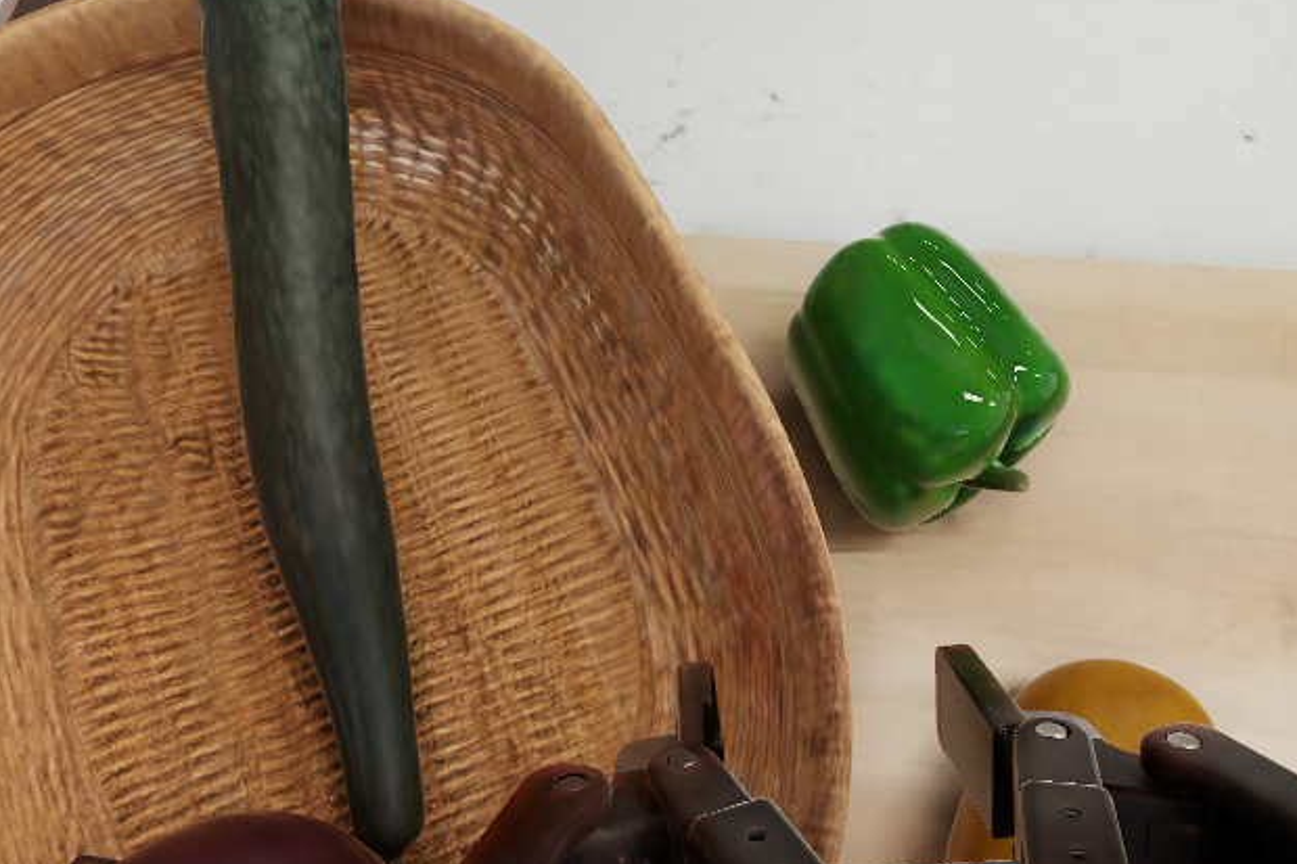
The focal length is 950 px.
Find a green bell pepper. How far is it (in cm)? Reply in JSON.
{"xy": [950, 408], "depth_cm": 26.2}
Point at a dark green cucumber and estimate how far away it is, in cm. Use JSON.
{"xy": [300, 197], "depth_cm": 27.1}
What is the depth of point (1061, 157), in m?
0.402
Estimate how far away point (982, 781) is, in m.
0.174
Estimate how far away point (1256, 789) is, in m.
0.137
